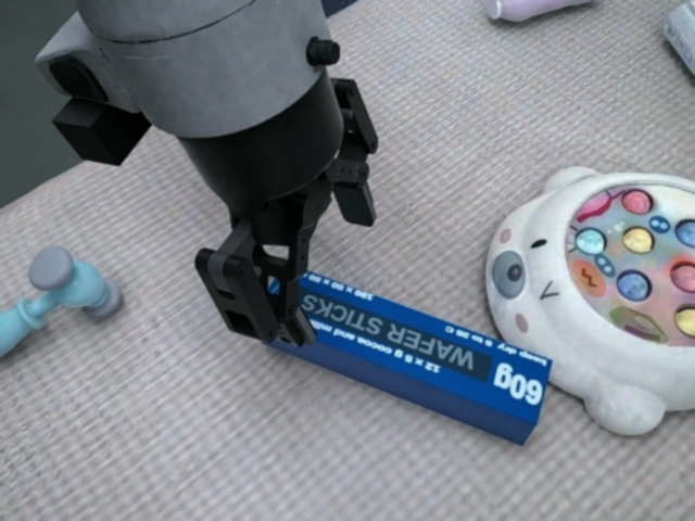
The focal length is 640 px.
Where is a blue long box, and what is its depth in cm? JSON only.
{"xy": [436, 372], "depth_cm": 43.1}
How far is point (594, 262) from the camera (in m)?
0.473
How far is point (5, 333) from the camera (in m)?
0.486
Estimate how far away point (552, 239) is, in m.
0.485
